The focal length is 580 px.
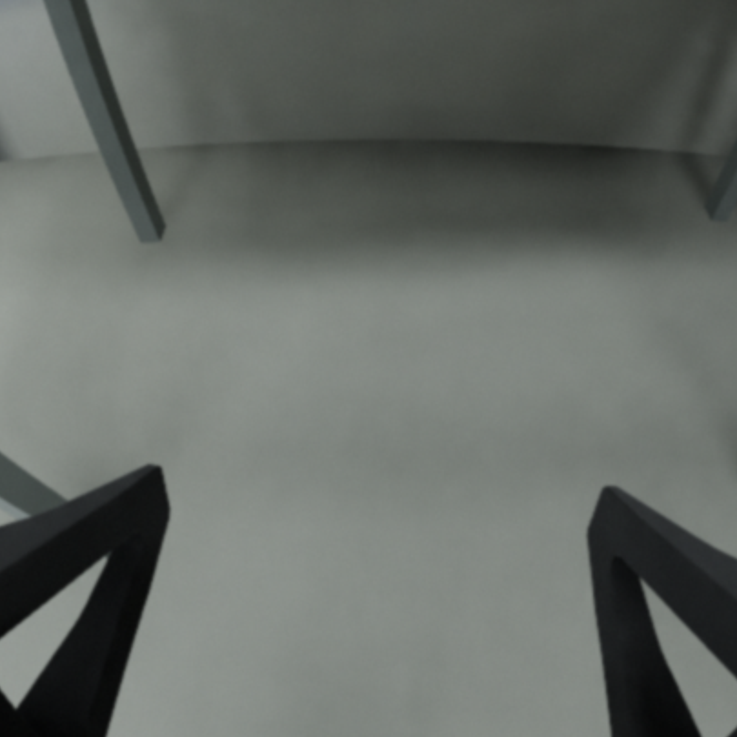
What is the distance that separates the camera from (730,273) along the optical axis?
0.887 meters

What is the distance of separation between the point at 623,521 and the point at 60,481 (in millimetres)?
821

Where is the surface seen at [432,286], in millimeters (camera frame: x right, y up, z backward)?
(100, 128, -895)

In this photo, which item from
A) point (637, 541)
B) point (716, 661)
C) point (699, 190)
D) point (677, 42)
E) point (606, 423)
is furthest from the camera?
point (699, 190)

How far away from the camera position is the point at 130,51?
89.5 cm

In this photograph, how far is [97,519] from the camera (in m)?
0.086

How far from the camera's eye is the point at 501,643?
631 mm

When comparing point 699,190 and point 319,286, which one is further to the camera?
point 699,190

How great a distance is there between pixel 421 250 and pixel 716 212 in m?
0.584

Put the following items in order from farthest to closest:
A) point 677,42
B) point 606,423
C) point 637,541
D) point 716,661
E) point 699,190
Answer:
point 699,190 > point 677,42 > point 606,423 > point 716,661 > point 637,541

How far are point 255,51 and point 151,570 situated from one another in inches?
39.92

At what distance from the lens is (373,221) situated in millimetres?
969

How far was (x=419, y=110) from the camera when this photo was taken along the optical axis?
1016 mm

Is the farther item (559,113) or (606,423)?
(559,113)

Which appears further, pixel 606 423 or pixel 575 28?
pixel 575 28

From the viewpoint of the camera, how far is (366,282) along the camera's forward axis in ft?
2.960

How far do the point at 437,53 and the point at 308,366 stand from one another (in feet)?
1.947

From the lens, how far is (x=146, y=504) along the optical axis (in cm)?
10.6

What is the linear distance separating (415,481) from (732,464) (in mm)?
463

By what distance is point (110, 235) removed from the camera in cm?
97.6

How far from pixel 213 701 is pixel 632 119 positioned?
1.214 m

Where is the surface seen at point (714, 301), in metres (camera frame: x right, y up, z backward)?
(0.592, 0.098, -0.860)

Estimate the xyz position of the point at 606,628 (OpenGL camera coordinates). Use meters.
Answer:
(0.045, -0.051, -0.097)
